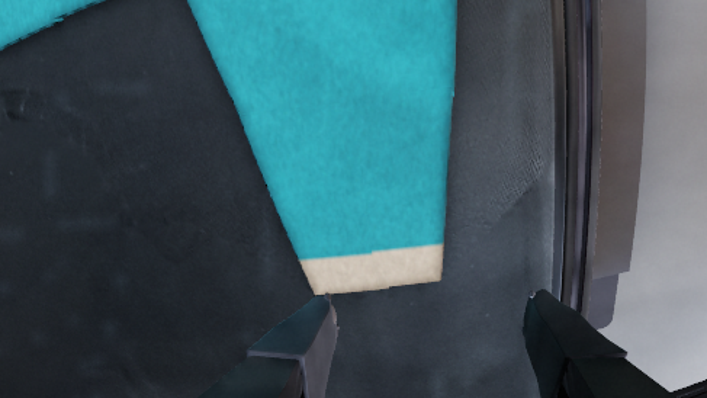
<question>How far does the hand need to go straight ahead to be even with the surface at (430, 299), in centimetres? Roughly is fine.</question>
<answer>9</answer>
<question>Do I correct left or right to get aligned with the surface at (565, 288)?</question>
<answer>right</answer>
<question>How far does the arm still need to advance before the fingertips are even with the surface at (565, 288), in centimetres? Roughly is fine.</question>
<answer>10</answer>
